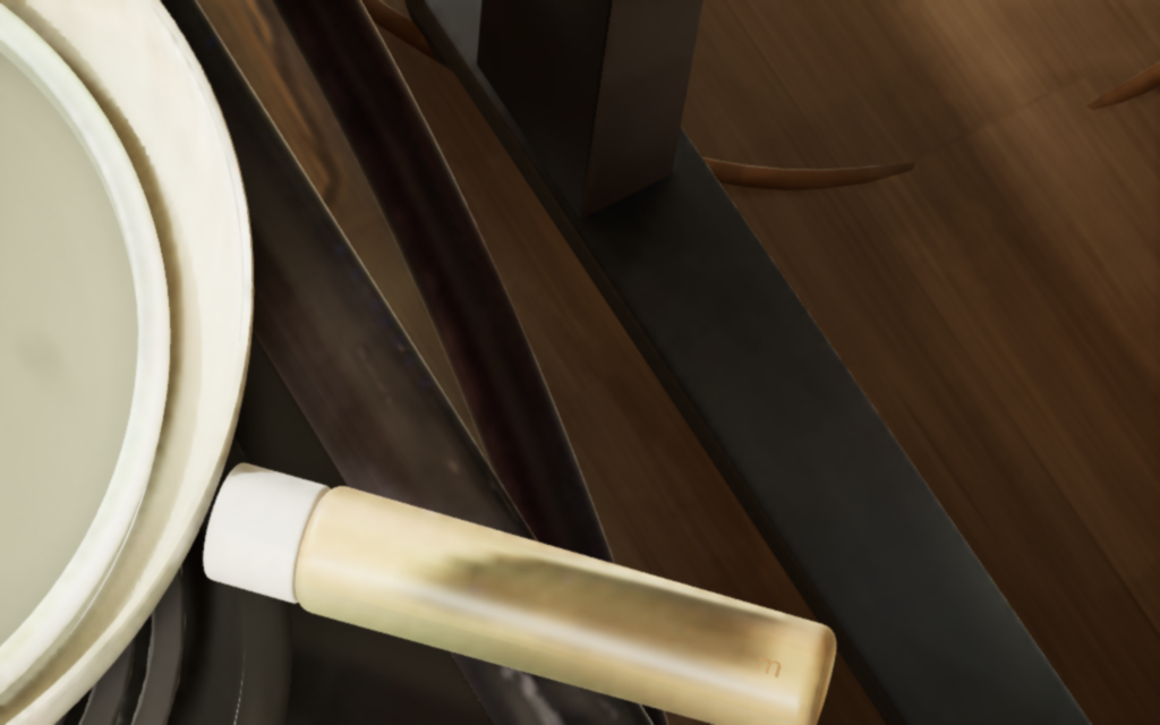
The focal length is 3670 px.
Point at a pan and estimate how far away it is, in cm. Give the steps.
Position in the image: (544, 605)
Edges: (210, 515), (826, 691)
Apparent size = sqrt((826 - 210)^2 + (691 - 515)^2) = 641 px
Real size ≈ 14.6 cm
Distance from the camera = focal length * real size / apparent size = 3670 * 14.6 / 641 = 83.6 cm
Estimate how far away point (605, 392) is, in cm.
193.7
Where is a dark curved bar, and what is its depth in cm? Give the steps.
Position in the image: (528, 436)
Edges: (419, 293), (492, 258)
Apparent size = sqrt((492 - 419)^2 + (293 - 258)^2) = 81 px
Real size ≈ 2.3 cm
Distance from the camera = focal length * real size / apparent size = 3670 * 2.3 / 81 = 104.2 cm
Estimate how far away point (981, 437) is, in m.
1.941
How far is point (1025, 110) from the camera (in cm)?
203.0
